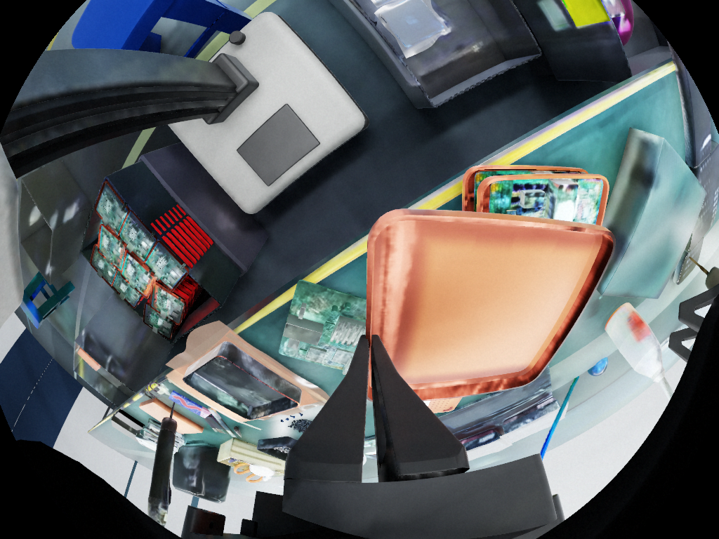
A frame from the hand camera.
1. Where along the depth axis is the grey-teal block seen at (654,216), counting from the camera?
13.6 centimetres
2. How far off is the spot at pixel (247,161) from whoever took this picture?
66.6 centimetres
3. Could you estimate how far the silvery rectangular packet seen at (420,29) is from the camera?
47.7 centimetres
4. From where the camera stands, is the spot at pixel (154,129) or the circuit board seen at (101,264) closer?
the circuit board seen at (101,264)
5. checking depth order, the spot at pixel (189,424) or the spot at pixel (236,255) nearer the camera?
the spot at pixel (189,424)
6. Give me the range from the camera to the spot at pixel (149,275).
59.6 centimetres
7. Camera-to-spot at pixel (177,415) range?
43.8 centimetres
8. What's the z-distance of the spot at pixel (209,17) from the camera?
39.2 centimetres
